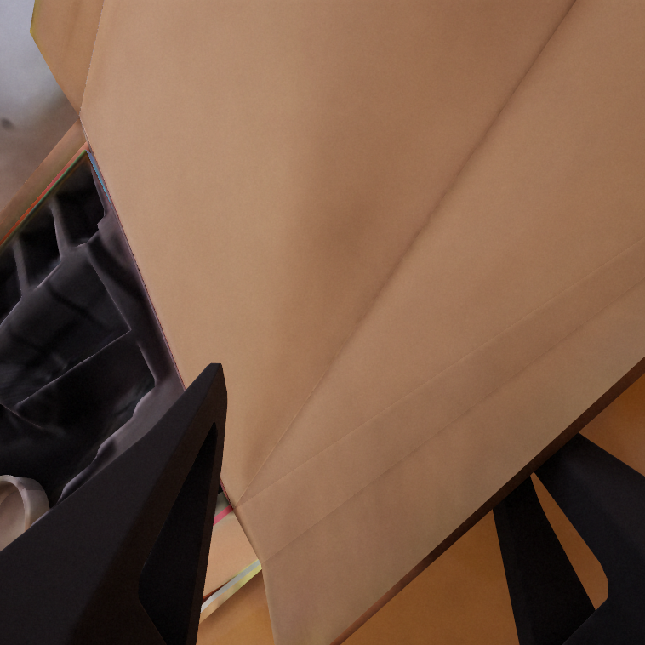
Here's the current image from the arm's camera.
From where the picture was taken, pixel 535,535 is about four inches away.
The camera is separated from pixel 520,431 by four inches.
From the lens, pixel 388,129 is about seven inches away.
